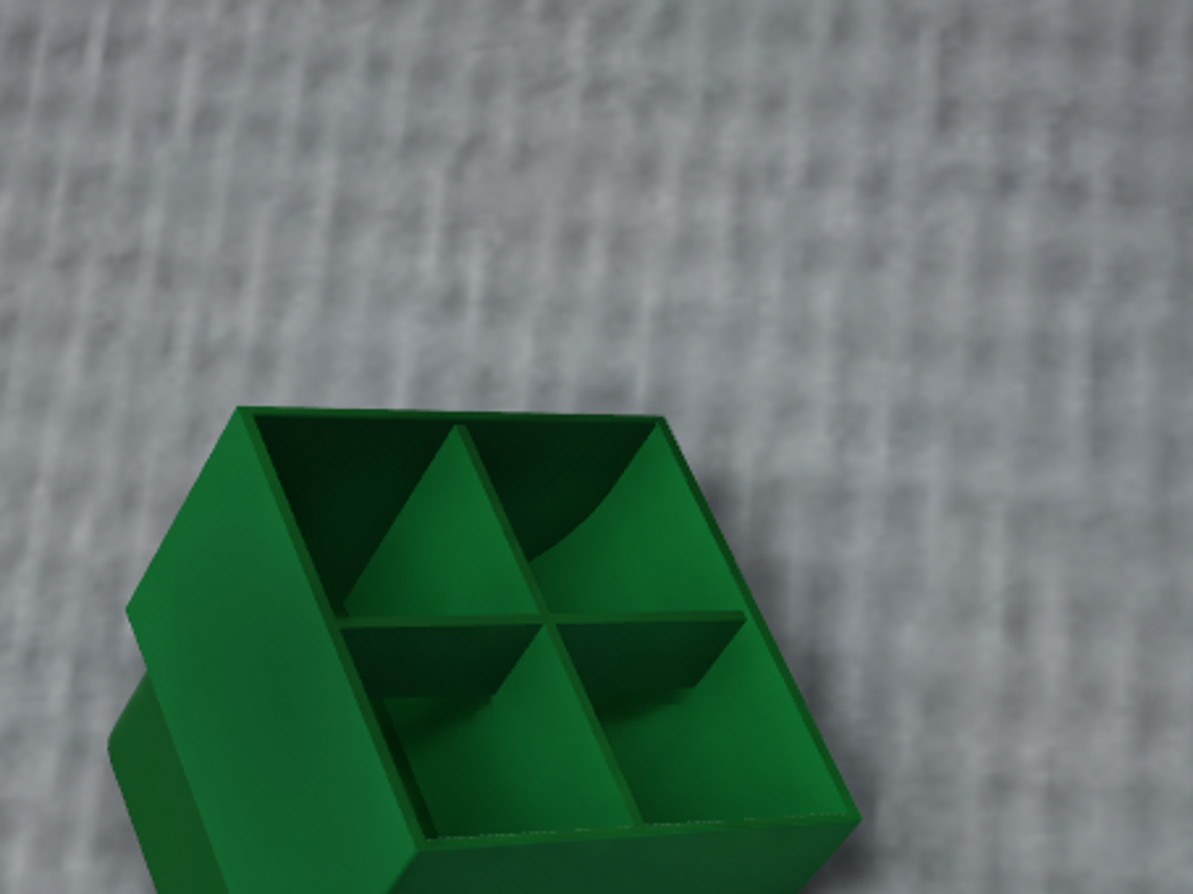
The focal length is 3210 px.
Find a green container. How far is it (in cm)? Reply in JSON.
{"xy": [483, 664], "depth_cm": 35.6}
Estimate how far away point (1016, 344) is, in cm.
39.4
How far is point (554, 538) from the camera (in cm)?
39.5
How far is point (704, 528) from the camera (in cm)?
37.5
